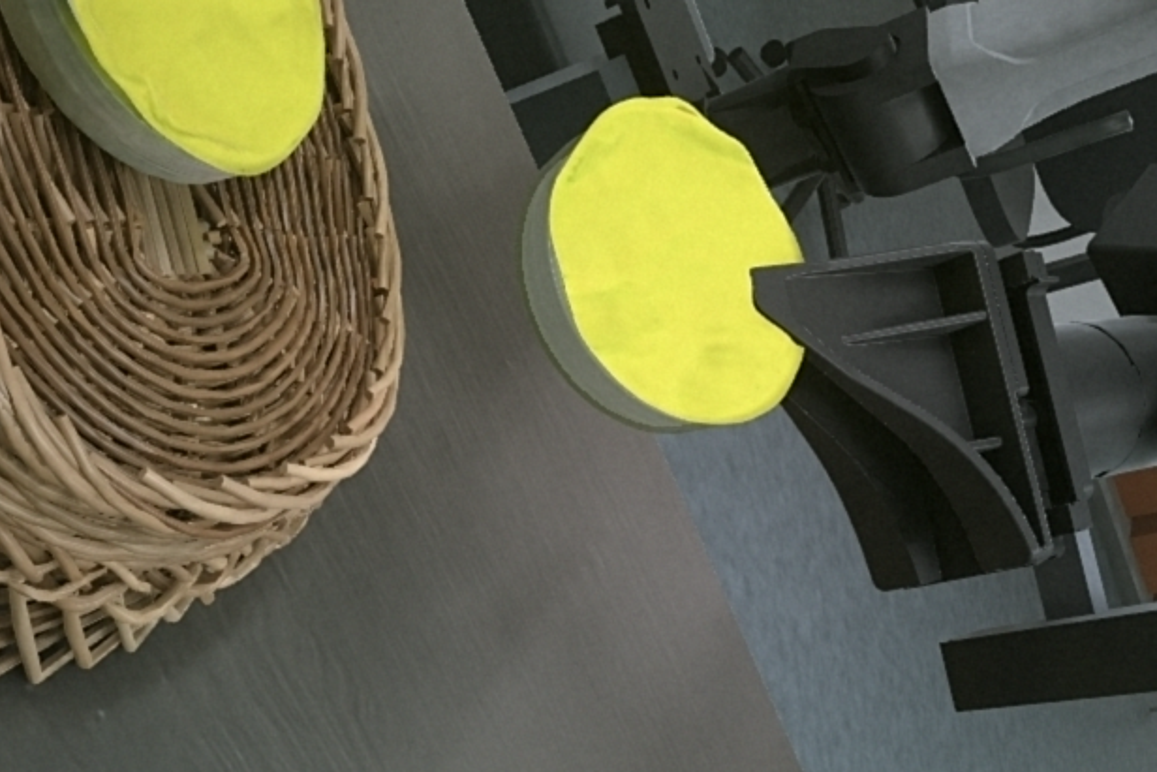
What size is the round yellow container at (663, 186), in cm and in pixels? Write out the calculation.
Actual span: about 8.6 cm
Edges: (588, 131), (733, 422)
Span in the image = sqrt((733 - 588)^2 + (422 - 131)^2) = 325 px
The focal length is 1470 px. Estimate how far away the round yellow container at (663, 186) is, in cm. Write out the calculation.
Depth = focal length * actual span / span in the image = 1470 * 8.6 / 325 = 38.9 cm
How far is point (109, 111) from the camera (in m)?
0.33
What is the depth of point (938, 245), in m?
0.44
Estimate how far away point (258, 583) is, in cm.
46.3
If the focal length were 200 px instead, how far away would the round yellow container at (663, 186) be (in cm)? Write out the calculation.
Depth = focal length * actual span / span in the image = 200 * 8.6 / 325 = 5.3 cm
